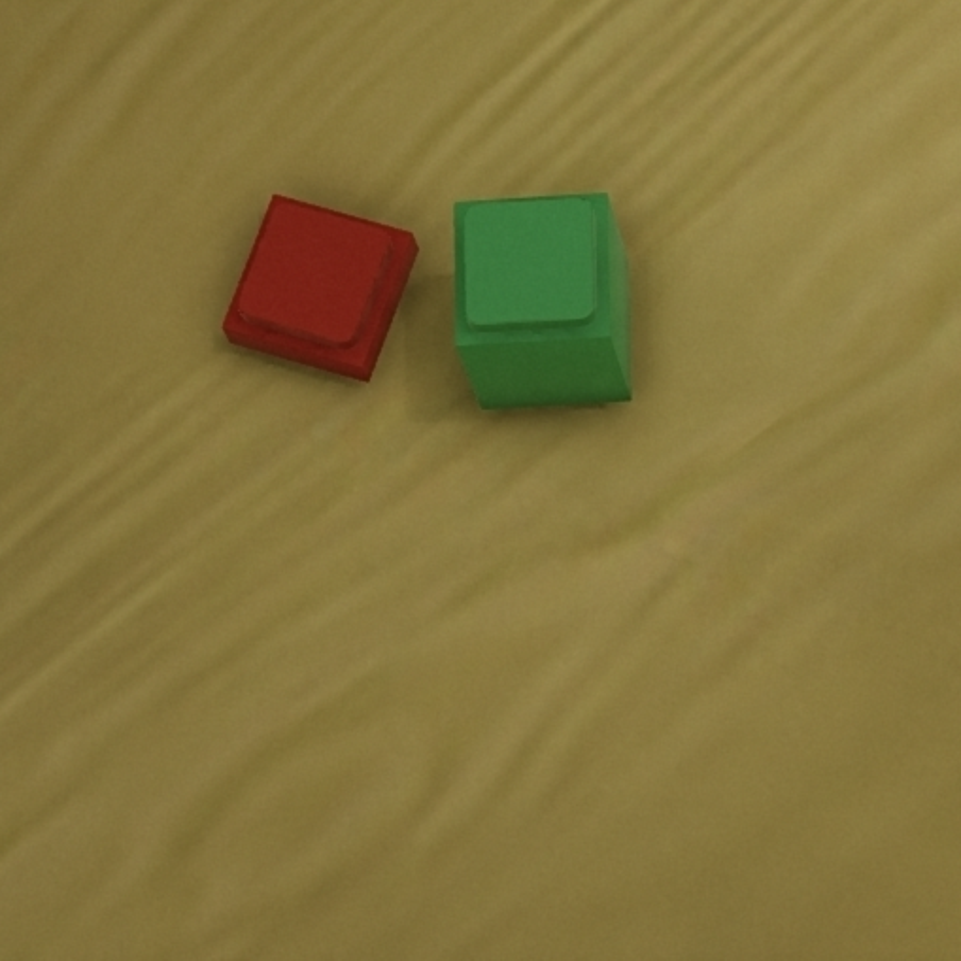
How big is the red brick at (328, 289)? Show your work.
Real size: about 3.3 cm
Endpoints: (245, 265), (396, 309)
Size in the image = sqrt((396 - 245)^2 + (309 - 265)^2) = 157 px
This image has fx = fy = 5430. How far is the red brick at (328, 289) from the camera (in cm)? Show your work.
Distance = focal length * real size / size in the image = 5430 * 3.3 / 157 = 114.1 cm
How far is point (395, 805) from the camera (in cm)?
111.5
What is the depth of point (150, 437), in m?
1.150
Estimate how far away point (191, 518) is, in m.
1.142
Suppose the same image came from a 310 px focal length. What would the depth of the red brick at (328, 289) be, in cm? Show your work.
Distance = focal length * real size / size in the image = 310 * 3.3 / 157 = 6.5 cm
